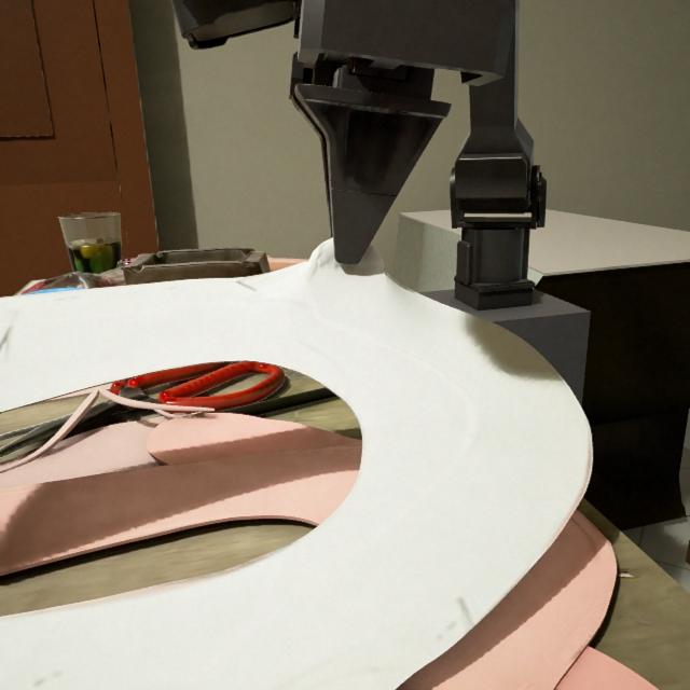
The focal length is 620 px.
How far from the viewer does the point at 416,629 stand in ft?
0.626

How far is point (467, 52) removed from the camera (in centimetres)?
17.8

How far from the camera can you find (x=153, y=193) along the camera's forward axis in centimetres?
158.4

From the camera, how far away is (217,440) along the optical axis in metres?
0.351

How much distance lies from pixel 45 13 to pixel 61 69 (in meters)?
0.108

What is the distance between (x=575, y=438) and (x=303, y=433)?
0.158 m

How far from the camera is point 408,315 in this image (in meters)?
0.286

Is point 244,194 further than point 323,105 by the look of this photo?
Yes

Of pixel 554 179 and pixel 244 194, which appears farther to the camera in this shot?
pixel 554 179

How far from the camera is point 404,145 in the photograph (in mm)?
252

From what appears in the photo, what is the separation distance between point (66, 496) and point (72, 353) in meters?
0.091

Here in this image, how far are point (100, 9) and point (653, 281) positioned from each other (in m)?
1.200

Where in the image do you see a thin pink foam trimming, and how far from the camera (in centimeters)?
[70,423], 36.2 centimeters

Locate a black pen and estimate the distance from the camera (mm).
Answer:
(306,396), 407 mm

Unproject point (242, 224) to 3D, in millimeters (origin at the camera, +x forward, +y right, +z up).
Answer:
(1662, -276, 322)

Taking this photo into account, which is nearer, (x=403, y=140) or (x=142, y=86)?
(x=403, y=140)

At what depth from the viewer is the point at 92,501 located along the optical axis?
11.58 inches

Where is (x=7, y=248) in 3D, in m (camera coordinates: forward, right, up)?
(1.384, -0.753, 0.215)

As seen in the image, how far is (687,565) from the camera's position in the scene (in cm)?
115.9
